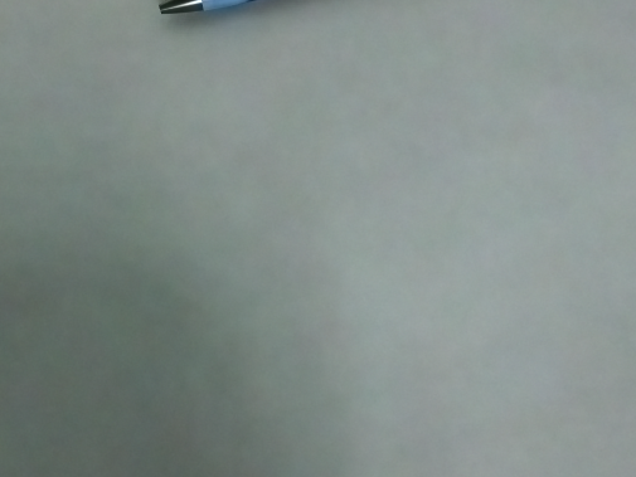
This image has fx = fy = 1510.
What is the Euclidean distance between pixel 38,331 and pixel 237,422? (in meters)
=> 0.065 m
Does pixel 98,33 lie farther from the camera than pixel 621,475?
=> yep
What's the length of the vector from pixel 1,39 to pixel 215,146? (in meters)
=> 0.087 m
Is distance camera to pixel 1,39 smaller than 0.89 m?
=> yep
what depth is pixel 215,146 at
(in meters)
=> 0.462 m
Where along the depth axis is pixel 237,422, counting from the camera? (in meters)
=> 0.411 m
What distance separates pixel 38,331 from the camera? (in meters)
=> 0.432 m
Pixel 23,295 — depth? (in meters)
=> 0.439 m
